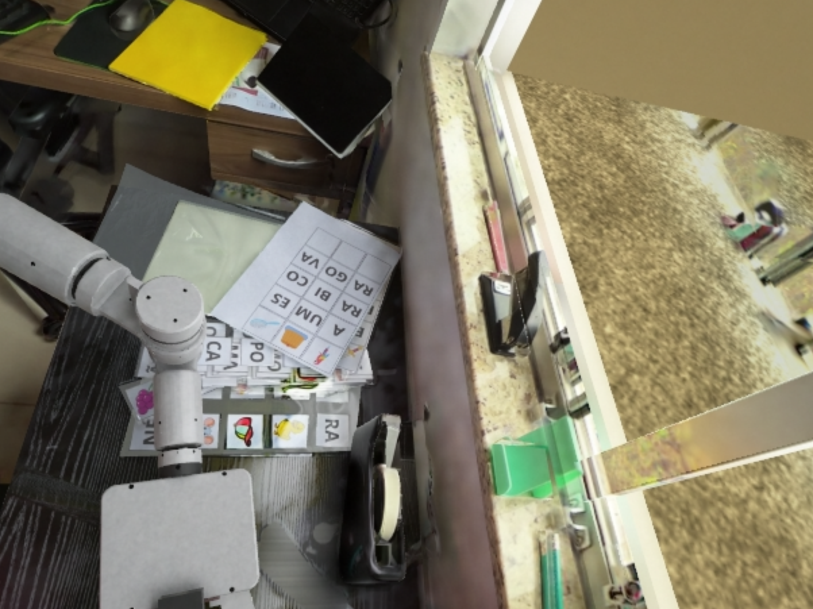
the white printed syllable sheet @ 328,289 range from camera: 30 inches.
